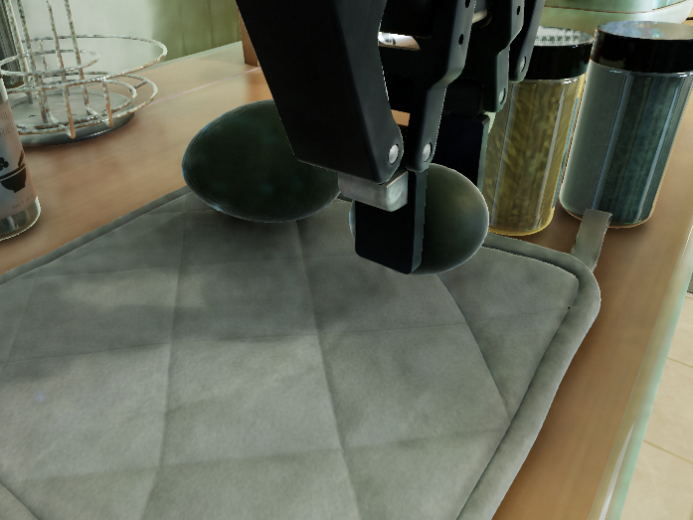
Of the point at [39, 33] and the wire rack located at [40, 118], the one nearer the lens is the wire rack located at [40, 118].
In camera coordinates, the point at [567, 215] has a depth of 29.6 cm.
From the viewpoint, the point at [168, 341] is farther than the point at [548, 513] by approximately 4.0 cm.
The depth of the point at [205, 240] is 25.6 cm.
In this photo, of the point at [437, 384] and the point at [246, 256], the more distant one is the point at [246, 256].
